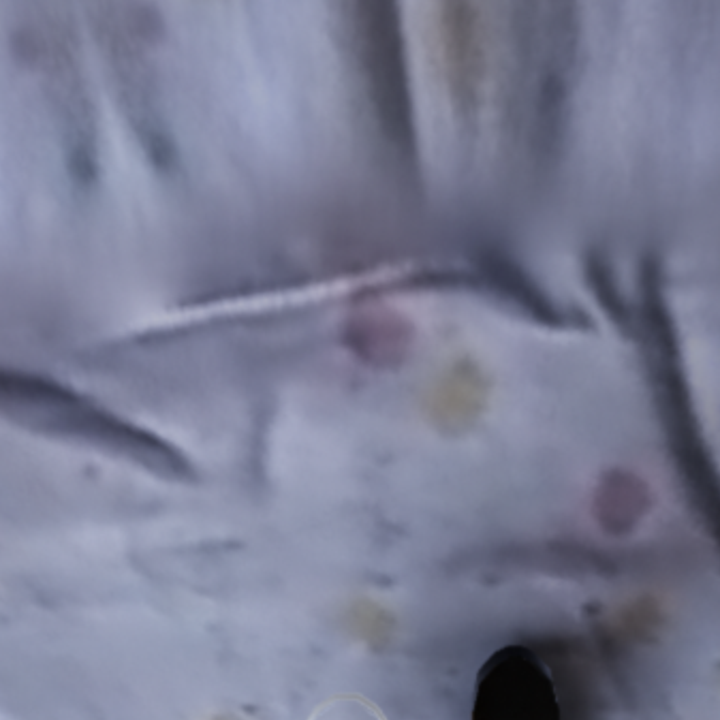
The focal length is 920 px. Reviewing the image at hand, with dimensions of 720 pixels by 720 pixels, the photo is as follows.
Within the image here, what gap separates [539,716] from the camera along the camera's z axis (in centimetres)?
12.6

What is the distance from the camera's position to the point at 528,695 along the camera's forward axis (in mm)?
125

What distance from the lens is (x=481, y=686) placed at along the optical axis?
0.410 feet

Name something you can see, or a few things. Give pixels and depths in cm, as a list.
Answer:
- black plastic fork (505,716): 12.6 cm

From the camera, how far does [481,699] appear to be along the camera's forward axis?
0.412 ft

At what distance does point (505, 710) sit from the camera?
126 millimetres

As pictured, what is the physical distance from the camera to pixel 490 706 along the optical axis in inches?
4.96
